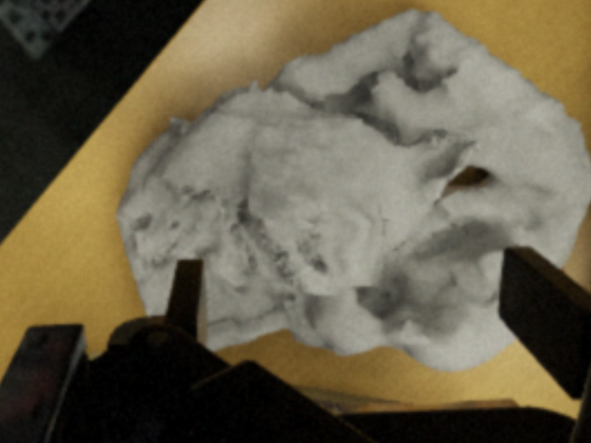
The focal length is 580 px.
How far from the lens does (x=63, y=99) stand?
0.995 metres

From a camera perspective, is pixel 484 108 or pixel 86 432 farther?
pixel 484 108

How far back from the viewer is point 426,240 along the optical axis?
0.311 m

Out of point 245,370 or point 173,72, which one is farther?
point 173,72

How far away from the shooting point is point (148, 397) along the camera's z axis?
0.110 metres

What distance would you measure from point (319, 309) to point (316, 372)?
3.69 inches

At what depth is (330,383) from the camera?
358 mm

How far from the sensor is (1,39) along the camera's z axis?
3.110ft

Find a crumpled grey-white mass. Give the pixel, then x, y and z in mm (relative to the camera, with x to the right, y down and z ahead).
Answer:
[276,224], at (-9, 1, 243)

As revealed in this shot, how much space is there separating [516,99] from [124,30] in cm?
86.5

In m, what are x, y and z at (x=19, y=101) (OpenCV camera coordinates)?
(-0.501, -0.217, 0.988)

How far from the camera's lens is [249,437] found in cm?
8.5

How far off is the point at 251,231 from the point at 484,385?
19.3 cm

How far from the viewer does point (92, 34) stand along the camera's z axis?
930mm

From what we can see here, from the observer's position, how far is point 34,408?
0.088m

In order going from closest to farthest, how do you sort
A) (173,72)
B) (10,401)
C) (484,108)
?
(10,401), (484,108), (173,72)

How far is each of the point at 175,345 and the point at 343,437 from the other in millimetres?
40

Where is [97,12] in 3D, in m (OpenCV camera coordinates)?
(-0.338, -0.357, 0.927)
